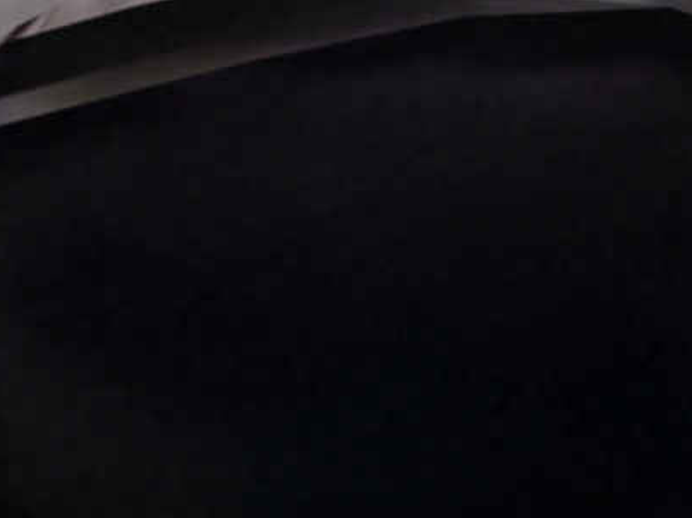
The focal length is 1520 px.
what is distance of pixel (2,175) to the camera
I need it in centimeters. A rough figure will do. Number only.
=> 8
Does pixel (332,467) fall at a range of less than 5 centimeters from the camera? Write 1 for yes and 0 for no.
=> 0
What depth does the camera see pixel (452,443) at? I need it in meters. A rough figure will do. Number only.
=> 0.09
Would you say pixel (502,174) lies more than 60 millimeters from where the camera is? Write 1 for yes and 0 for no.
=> 1
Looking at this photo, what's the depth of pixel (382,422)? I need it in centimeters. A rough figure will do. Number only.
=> 9
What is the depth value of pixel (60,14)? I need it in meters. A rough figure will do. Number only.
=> 0.11
